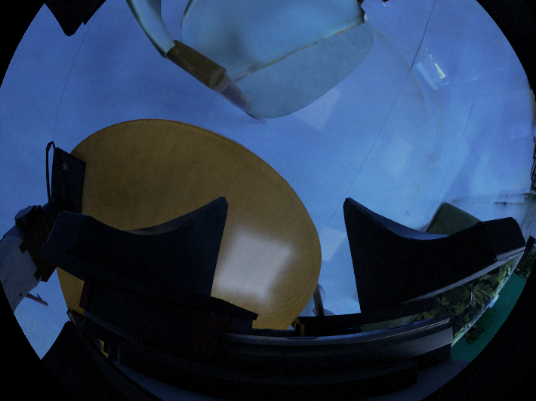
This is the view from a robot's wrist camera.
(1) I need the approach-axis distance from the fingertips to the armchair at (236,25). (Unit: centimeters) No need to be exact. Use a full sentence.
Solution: Only counting the approach direction, the armchair at (236,25) is forward of the fingertip plane by 40 centimeters.
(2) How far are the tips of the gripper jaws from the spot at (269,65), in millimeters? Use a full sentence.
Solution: Right now, the spot at (269,65) is 373 millimeters from the gripper tips.
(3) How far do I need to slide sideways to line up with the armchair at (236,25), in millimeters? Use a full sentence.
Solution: The left-right offset of the armchair at (236,25) with respect to the end effector is 116 millimeters left.
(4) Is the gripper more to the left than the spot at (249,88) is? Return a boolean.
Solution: False
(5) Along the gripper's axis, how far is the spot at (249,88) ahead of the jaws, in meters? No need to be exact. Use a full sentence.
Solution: The along-axis distance from the fingertips to the spot at (249,88) works out to 0.33 meters.
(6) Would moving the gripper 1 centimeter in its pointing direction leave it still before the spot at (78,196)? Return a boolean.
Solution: True
